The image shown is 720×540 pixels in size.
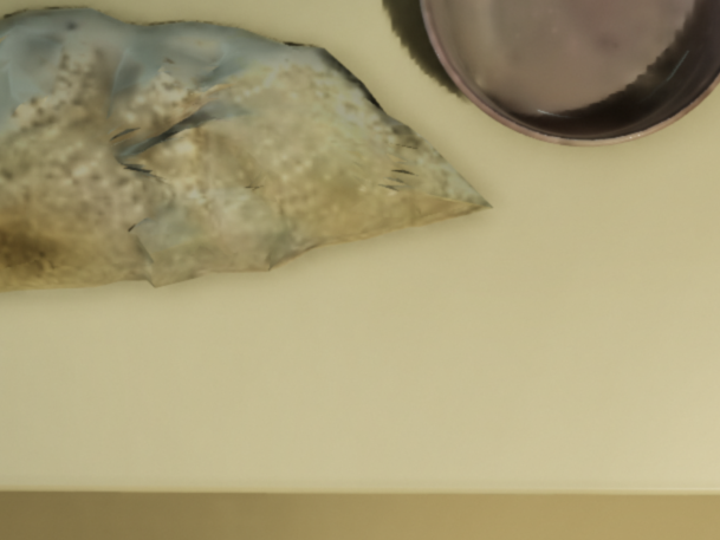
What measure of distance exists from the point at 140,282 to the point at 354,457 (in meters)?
0.107

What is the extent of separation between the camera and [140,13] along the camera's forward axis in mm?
462

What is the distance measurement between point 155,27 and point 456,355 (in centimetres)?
16.9

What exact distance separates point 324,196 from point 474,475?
0.119 m

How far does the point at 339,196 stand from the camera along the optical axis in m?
0.426

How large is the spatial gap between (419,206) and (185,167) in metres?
0.087

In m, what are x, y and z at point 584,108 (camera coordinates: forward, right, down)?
(0.434, 0.086, -0.062)

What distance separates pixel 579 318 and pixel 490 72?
0.100 metres

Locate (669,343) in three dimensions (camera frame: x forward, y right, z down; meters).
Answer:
(0.425, 0.119, 0.028)

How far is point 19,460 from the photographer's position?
0.445 metres

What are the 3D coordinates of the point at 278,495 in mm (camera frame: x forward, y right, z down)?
(649, -47, 130)

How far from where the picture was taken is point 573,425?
0.425 meters

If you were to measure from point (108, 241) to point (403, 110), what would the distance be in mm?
122

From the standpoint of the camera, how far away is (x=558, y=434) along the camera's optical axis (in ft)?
1.394

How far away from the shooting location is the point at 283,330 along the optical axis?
1.446 feet

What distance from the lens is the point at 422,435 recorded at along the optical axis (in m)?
0.430

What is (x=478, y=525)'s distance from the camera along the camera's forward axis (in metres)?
0.635

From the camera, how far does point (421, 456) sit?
16.89 inches
